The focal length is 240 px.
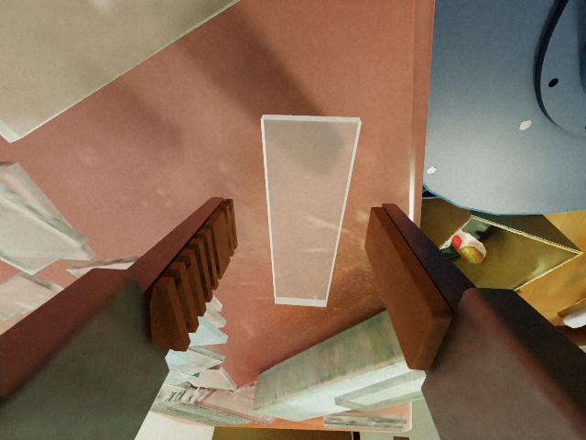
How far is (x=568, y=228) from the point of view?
2.421 feet

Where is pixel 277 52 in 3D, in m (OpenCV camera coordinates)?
(-0.004, -0.041, 0.059)

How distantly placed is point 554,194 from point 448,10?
12.87 inches

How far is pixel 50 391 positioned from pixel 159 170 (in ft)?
0.237

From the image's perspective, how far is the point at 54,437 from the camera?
2.4 cm

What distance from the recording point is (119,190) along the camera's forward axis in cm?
9.0

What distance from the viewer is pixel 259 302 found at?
0.136m

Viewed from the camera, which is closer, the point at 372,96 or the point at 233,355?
the point at 372,96

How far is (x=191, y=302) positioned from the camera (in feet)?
0.151

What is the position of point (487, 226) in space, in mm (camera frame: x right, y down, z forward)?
(529, 19, 651)

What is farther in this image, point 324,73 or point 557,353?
point 324,73

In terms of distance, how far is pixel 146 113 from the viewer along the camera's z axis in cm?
7.1

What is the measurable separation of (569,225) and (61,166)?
44.49 inches

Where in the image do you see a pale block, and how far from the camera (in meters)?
(321, 380), 0.144 meters

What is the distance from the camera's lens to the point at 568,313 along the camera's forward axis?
1.037 meters

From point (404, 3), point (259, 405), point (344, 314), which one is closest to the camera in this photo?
point (404, 3)

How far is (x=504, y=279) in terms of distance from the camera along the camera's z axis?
0.592 meters

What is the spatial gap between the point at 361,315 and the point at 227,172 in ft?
0.361
